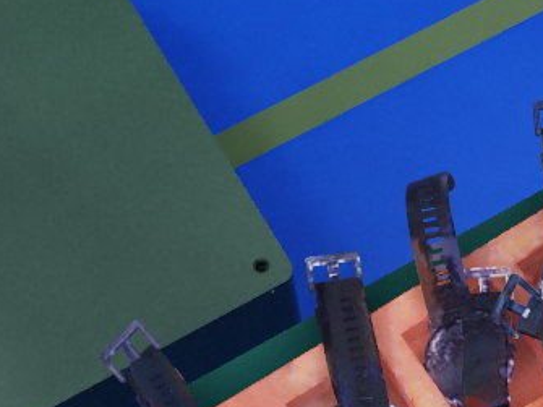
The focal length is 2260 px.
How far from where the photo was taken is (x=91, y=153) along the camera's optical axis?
1.78 m

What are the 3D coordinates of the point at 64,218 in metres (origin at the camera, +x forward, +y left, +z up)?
(1.756, 0.160, -0.011)

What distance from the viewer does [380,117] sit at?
205.6 centimetres

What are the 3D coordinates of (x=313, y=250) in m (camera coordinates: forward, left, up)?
(2.006, -0.037, -0.042)

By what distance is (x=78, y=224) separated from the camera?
175.2cm

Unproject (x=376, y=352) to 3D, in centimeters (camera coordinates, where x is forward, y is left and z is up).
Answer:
(109.9, -5.1, -7.2)

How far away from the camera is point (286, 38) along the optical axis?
2.10m

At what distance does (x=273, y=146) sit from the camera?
2052mm

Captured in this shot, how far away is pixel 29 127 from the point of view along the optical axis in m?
1.79

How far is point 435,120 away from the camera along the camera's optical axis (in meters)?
2.05

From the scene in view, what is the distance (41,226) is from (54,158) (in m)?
0.06

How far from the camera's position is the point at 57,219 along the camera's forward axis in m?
1.76

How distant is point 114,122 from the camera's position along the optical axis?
5.864 ft
